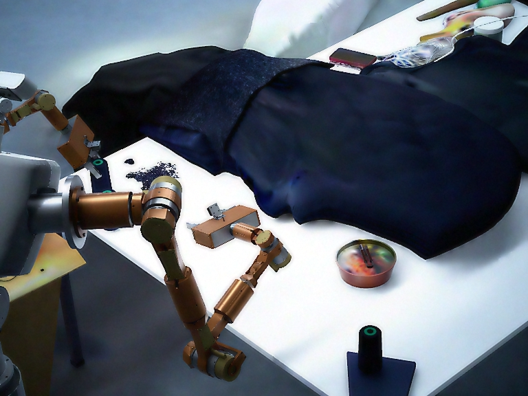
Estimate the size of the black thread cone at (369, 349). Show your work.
True span ≈ 12.1 cm
Endpoints: (369, 325), (369, 373)
Span in the image = 373 − 325 = 48 px
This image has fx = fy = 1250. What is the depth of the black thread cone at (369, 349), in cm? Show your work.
Distance = focal length × true span ÷ span in the image = 1250 × 12.1 ÷ 48 = 315.1 cm
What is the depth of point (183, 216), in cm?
363.6
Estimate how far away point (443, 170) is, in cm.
348.9
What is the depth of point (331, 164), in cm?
351.7
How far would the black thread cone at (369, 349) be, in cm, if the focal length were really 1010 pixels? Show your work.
Distance = focal length × true span ÷ span in the image = 1010 × 12.1 ÷ 48 = 254.6 cm
